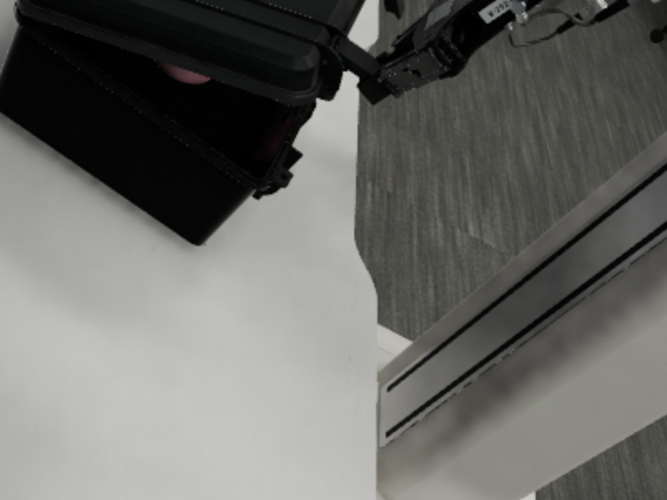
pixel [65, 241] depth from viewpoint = 68.2 centimeters.
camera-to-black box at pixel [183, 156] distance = 68.9 centimeters.
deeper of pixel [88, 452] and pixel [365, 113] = Pixel [365, 113].
